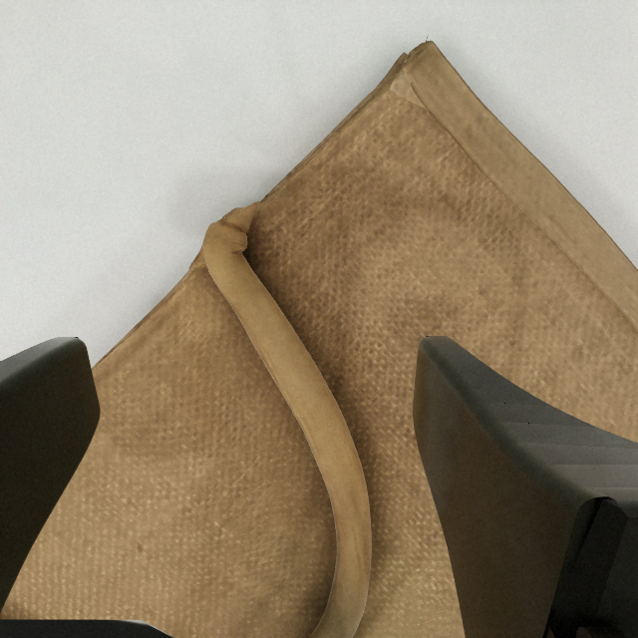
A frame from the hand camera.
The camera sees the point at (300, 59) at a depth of 0.216 m.
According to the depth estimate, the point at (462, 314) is 0.203 m from the camera.
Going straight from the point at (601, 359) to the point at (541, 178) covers 0.072 m.
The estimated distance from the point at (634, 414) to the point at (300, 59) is 0.192 m.
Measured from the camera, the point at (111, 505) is 0.192 m away.
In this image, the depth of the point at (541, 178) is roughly 0.196 m.
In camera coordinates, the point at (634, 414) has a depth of 0.198 m.
